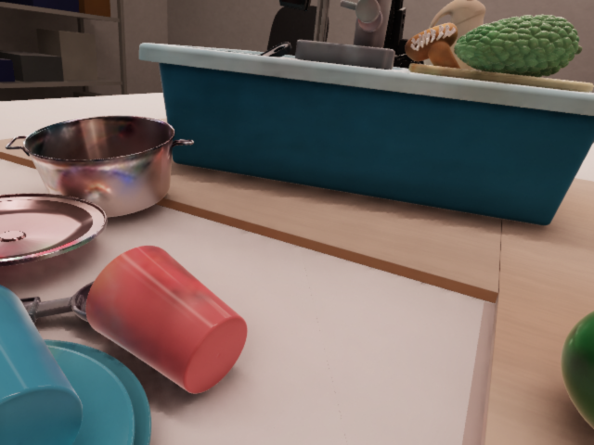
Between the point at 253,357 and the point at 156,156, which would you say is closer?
the point at 253,357

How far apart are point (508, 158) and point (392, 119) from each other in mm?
98

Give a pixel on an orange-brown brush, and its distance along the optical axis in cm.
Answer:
[443,38], 33.8 cm

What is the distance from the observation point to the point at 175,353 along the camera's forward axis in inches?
5.86

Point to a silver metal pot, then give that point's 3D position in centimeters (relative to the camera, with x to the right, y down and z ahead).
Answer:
[116,165], at (-11.7, -3.7, 27.8)

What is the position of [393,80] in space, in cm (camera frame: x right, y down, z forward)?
(7.5, -11.0, 33.0)

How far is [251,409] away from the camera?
0.16 meters

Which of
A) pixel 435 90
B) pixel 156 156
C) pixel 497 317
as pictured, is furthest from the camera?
pixel 435 90

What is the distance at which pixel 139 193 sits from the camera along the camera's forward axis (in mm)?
300

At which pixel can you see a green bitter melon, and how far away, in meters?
(516,51), 0.314 meters

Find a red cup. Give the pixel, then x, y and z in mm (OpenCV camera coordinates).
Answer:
(169, 307), at (-47, 31, 156)

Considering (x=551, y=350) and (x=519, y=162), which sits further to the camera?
(x=519, y=162)

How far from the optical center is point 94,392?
0.479ft

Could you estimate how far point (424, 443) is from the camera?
0.15 meters

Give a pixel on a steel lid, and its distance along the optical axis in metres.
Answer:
(35,217), 0.267 metres

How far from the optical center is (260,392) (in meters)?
0.17

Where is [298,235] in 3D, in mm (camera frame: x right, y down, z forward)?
(1, 9, 296)

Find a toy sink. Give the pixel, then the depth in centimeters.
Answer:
(308, 130), 37.5 centimeters

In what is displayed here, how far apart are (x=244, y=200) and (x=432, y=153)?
6.36 inches

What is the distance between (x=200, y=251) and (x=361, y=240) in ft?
0.36

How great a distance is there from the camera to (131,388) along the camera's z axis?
151 millimetres

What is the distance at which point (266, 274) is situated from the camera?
0.836 ft

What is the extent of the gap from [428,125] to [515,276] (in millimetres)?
141
